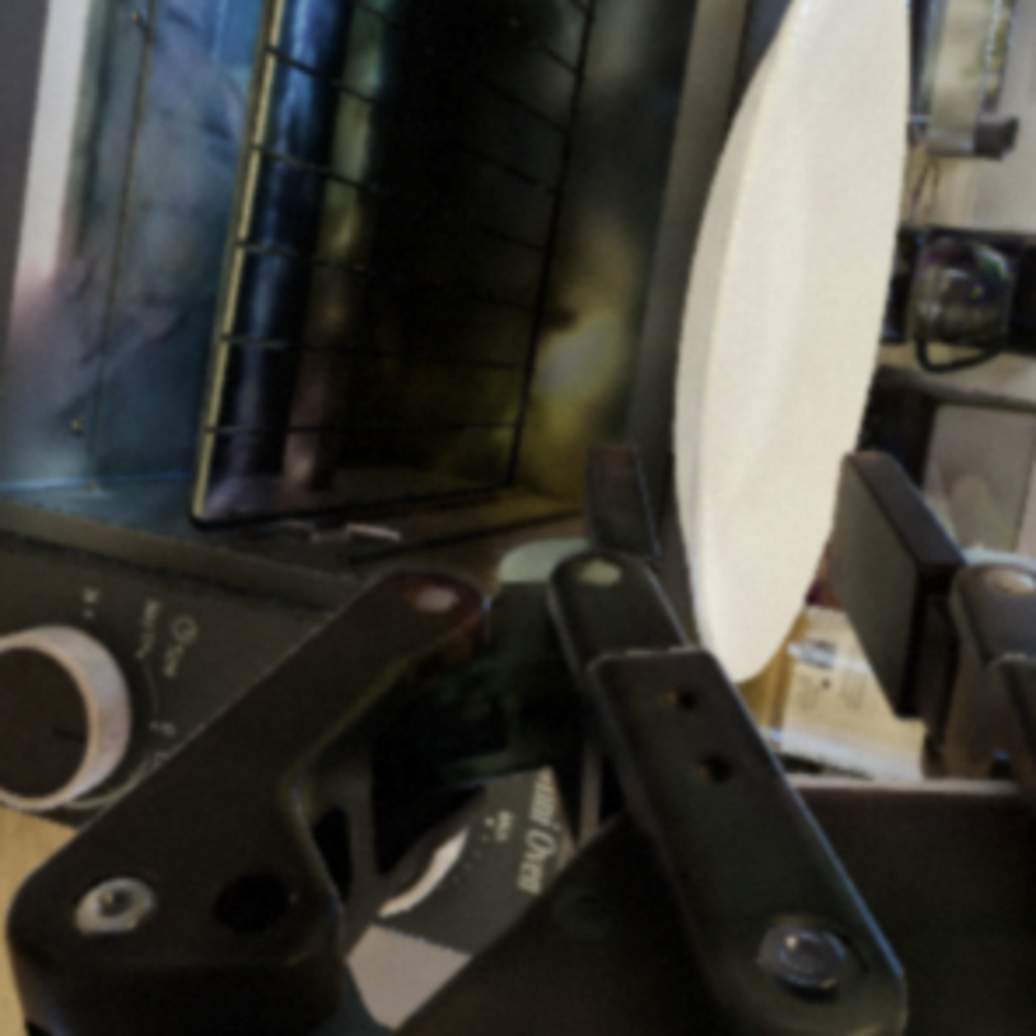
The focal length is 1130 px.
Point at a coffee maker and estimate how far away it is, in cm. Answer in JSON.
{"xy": [964, 295], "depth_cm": 167.8}
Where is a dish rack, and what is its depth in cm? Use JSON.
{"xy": [943, 124], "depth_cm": 157.7}
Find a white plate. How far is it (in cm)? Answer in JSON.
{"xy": [757, 453], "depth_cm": 30.1}
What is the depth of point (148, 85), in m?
0.32
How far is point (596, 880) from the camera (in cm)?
8.7
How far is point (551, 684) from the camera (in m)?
0.12
